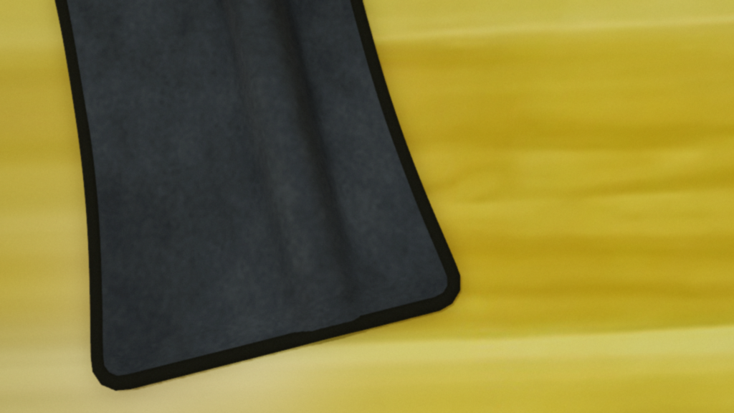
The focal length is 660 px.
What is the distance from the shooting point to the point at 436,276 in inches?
11.04

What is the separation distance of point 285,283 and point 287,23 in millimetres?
118

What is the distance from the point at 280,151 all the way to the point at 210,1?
9.0 centimetres

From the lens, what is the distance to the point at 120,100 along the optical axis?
0.975ft

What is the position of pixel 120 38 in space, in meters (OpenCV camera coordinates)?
(-0.113, -0.077, 0.304)

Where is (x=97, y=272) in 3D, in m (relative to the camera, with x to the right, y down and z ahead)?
(-0.113, 0.028, 0.278)

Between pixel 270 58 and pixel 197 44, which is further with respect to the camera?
pixel 197 44

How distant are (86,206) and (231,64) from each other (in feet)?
0.293

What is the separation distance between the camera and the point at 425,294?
27.8 cm

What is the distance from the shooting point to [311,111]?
0.293m

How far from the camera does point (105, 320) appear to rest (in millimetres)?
273

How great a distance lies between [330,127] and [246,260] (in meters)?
0.070

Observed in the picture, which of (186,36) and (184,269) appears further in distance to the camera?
(186,36)

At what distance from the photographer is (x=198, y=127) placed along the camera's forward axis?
29.4 centimetres

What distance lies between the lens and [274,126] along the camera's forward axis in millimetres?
277

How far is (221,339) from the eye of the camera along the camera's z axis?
0.893 feet
